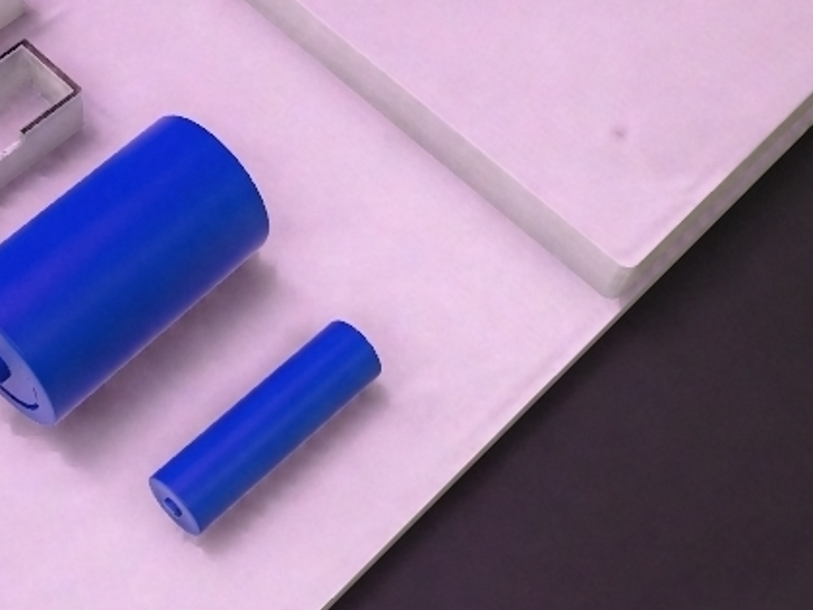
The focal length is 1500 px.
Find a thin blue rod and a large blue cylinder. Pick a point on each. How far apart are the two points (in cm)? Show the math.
Thin blue rod: at (180, 487), depth ≈ 27.4 cm
Large blue cylinder: at (142, 235), depth ≈ 27.7 cm
Offset in the image plane ≈ 4.7 cm
Depth offset = 27.7 - 27.4 = 0.3 cm
Distance = √(offset in the image plane² + depth offset²) = √(4.7² + 0.3²) = 4.7 cm
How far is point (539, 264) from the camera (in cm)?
31.9
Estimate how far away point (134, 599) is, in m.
0.28
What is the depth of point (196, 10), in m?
0.34
